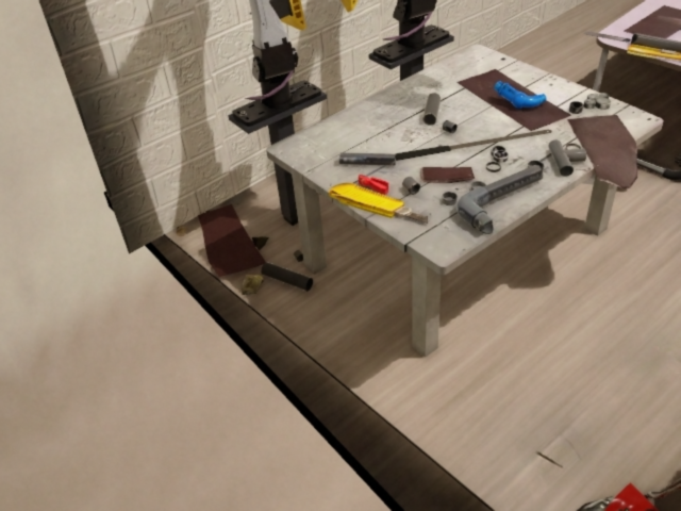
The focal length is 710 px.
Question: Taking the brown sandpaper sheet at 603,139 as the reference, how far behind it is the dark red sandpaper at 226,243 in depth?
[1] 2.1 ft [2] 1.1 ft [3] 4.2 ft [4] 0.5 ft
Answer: 2

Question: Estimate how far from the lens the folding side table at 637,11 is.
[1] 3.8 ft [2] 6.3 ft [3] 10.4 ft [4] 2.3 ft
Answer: 2

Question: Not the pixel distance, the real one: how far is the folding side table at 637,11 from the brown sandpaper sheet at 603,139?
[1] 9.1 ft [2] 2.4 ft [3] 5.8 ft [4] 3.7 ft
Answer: 2

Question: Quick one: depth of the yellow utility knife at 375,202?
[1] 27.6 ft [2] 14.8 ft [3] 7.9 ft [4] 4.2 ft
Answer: 4

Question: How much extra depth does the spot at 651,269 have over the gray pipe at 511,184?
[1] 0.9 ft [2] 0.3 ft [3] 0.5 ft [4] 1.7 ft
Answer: 1

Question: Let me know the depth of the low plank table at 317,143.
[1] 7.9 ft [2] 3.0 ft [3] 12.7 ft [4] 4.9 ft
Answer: 4

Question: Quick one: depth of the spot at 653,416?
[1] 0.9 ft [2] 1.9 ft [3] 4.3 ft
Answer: 3

